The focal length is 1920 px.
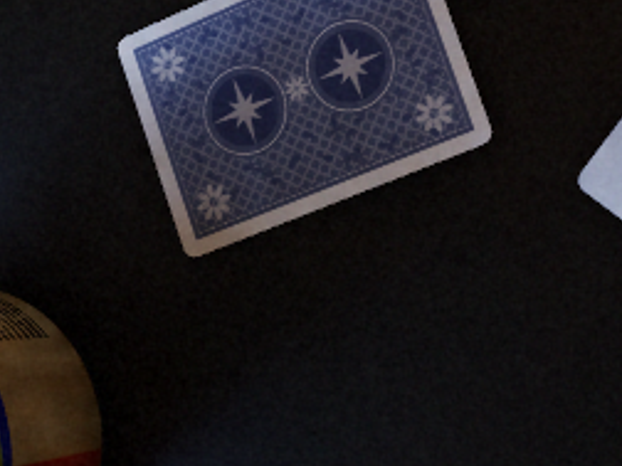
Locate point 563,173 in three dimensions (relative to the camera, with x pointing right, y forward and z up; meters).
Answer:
(0.062, 0.480, 0.015)

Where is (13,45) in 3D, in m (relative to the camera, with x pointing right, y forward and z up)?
(-0.083, 0.532, 0.053)

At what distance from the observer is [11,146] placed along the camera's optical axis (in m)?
0.533

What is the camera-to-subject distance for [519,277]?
1.585ft

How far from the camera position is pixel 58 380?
50.3 cm

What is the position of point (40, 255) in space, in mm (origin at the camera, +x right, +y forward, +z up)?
(-75, 529, -6)

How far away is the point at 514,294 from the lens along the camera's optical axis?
1.586 feet

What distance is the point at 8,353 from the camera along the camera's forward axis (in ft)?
1.600

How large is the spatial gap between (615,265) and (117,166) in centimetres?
13.7

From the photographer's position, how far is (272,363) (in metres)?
0.505

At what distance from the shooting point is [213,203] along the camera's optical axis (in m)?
0.509

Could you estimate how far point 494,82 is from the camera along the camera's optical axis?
48.6cm

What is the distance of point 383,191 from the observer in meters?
0.495
